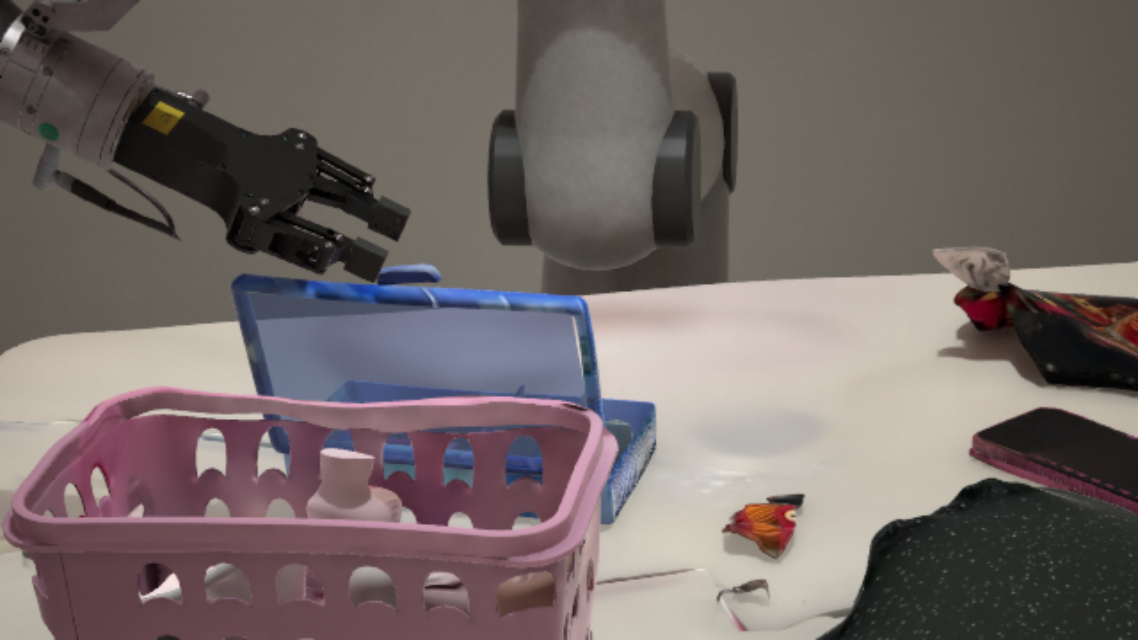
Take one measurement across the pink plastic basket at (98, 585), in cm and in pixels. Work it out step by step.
True span ≈ 25.6 cm
Edge pixels: (7, 512), (600, 512)
Apparent span = 600 - 7 = 593 px
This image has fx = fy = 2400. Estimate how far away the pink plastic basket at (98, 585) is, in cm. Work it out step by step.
Depth = focal length × true span / apparent span = 2400 × 25.6 / 593 = 103.6 cm
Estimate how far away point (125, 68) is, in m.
1.238
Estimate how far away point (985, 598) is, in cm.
114.2
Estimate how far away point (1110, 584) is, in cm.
116.1
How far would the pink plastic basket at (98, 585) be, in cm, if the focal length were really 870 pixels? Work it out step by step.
Depth = focal length × true span / apparent span = 870 × 25.6 / 593 = 37.6 cm
